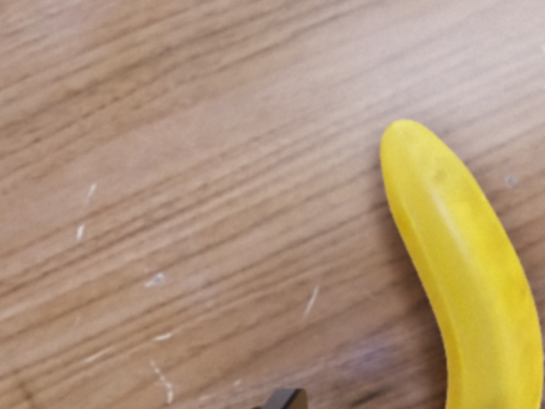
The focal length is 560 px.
Report the depth value at the banana located at <462, 251>. (in centimetres) No need to be exact.
Answer: Roughly 18 centimeters from the viewpoint.
Guess how far the spot at pixel <156, 402> is from the lens. (in centimetres) No need to be exact.
Answer: I'd estimate 25 centimeters.
Less than 9 centimeters from the camera: is that where the spot at pixel <539, 276> is?
Answer: no
Which has the larger distance to the camera, the spot at pixel <447, 157> or the spot at pixel <71, 106>?
Answer: It would be the spot at pixel <71, 106>.
